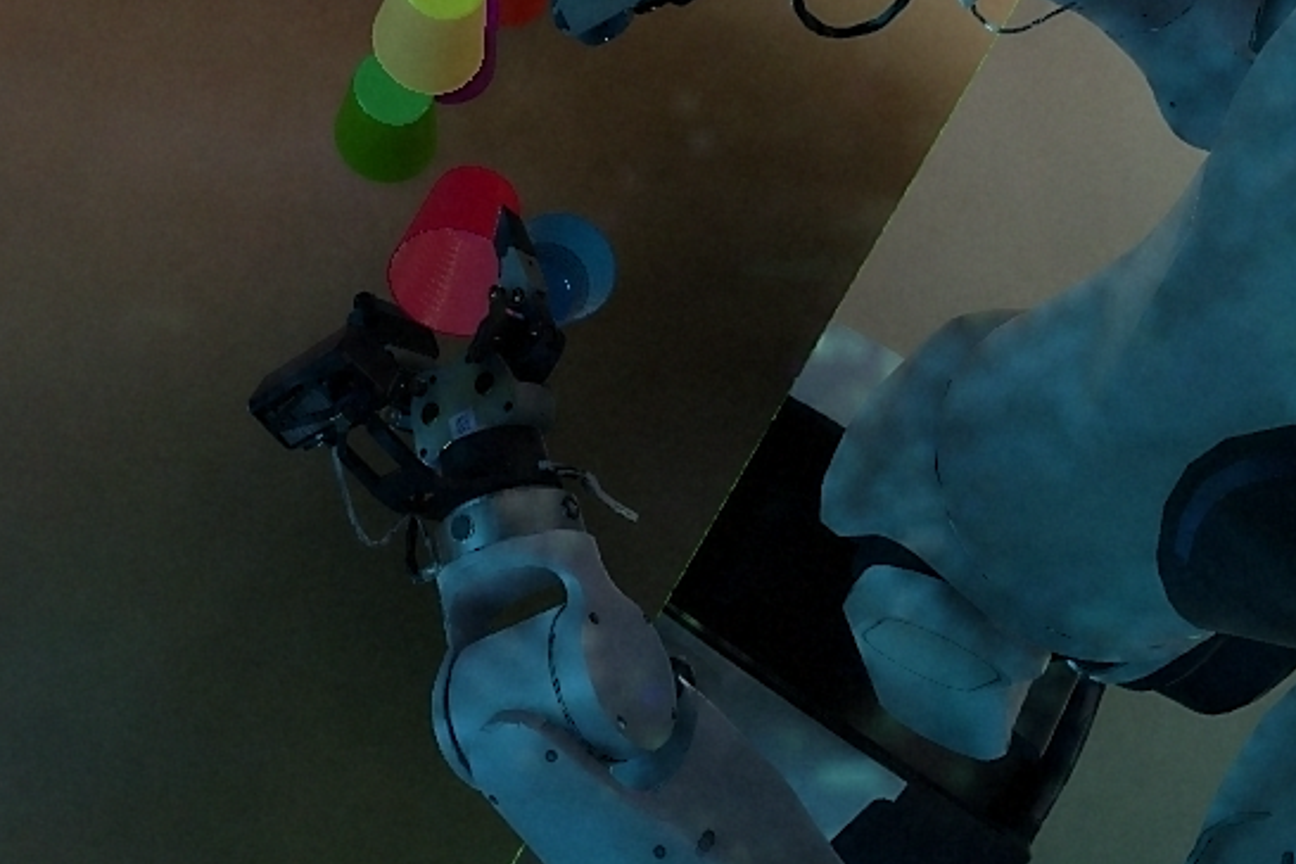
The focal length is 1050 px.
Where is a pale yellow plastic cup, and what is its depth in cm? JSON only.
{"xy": [418, 8], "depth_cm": 64.2}
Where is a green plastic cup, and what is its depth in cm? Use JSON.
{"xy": [392, 148], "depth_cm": 74.3}
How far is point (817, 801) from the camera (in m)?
1.187
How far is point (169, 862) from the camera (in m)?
0.692
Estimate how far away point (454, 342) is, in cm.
78.5
